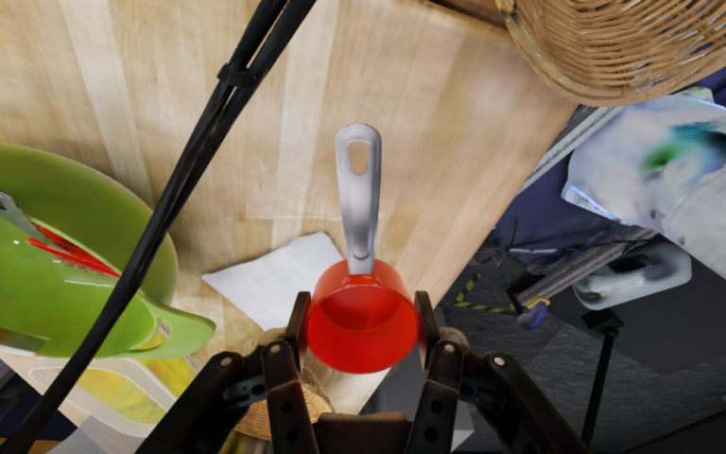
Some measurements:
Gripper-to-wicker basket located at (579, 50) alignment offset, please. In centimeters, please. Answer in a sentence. The move is 11.7 cm right and 13.7 cm up.
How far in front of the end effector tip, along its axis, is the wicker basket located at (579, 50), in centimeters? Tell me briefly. Approx. 3.6 cm.
